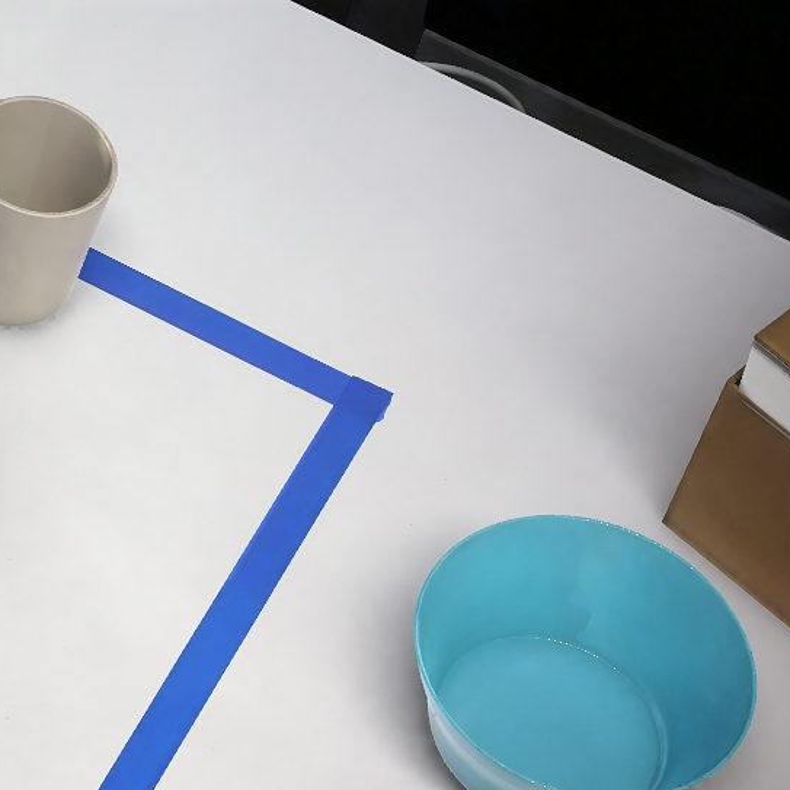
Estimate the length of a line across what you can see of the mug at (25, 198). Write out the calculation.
Real size ≈ 12.1 cm
Edge pixels: (14, 96), (40, 321)
Size in pixels = √((40 − 14)² + (321 − 96)²) = 226 px
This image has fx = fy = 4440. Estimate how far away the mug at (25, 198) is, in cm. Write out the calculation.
Depth = focal length × real size / size in pixels = 4440 × 12.1 / 226 = 237.7 cm
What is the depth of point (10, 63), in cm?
247.1
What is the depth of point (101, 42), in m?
2.495
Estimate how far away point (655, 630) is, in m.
2.267
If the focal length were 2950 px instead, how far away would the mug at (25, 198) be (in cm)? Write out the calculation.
Depth = focal length × real size / size in pixels = 2950 × 12.1 / 226 = 157.9 cm
